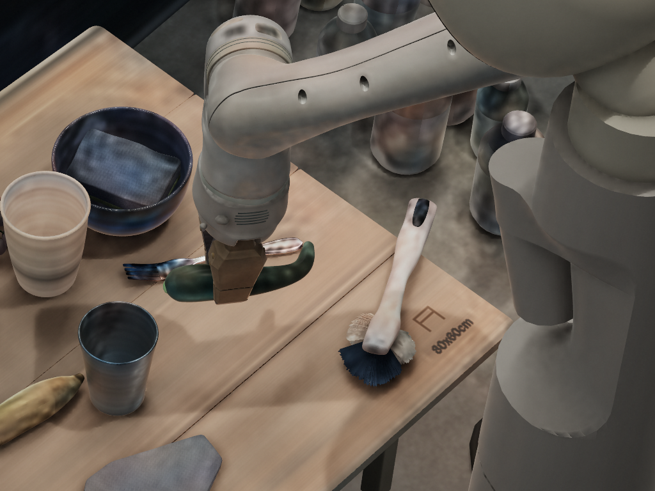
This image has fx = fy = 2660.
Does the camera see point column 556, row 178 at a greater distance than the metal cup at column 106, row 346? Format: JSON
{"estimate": false}
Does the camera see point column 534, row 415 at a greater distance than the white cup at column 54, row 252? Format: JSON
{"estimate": false}
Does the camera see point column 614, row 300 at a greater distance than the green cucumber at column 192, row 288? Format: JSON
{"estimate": false}
